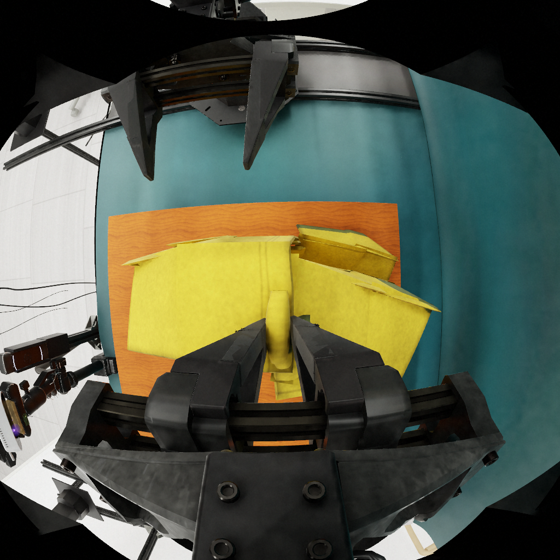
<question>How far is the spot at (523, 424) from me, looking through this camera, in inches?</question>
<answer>10.1 inches</answer>
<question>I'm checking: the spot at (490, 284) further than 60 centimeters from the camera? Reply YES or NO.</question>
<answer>NO</answer>
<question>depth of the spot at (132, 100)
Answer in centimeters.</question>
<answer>14.2 centimeters</answer>
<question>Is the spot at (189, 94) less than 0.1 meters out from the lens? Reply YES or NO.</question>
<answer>NO</answer>
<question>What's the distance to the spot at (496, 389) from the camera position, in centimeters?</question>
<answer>33.7 centimeters</answer>
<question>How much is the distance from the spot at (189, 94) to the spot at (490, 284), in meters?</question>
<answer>0.495 meters</answer>
